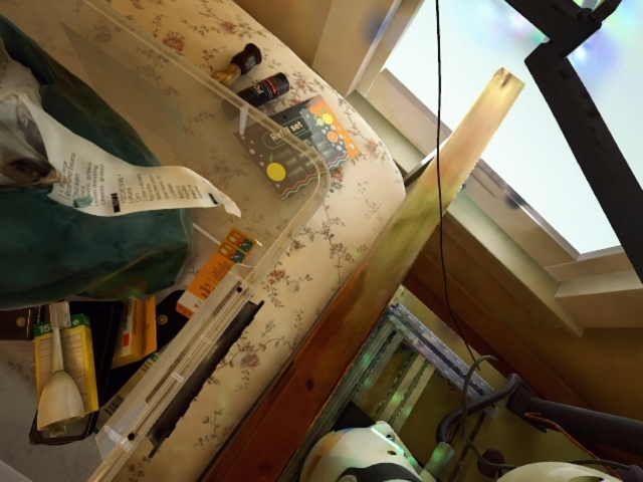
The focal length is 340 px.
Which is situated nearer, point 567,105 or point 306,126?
point 567,105

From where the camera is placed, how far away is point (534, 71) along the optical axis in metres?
0.304

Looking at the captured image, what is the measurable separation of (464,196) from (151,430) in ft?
3.338

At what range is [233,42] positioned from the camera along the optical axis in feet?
2.029

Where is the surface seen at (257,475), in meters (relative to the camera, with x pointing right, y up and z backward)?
(-0.074, -0.273, -0.390)

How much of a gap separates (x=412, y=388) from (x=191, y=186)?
1.491 ft

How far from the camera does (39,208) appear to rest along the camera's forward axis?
250 mm

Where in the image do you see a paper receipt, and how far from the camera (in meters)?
(115, 197), 0.303 meters

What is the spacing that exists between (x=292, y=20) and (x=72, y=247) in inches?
35.99

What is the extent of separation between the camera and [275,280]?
539 millimetres

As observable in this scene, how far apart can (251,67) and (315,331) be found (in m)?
0.460

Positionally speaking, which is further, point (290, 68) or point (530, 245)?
point (530, 245)

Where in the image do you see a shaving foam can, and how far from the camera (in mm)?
[254,92], 547 mm

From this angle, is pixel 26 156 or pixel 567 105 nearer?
pixel 26 156

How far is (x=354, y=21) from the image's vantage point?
0.806 metres

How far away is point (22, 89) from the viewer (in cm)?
27.0

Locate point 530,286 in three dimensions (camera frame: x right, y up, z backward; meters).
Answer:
(0.634, -0.138, -1.015)

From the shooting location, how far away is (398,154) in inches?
39.75

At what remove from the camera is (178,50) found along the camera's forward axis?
0.577 meters
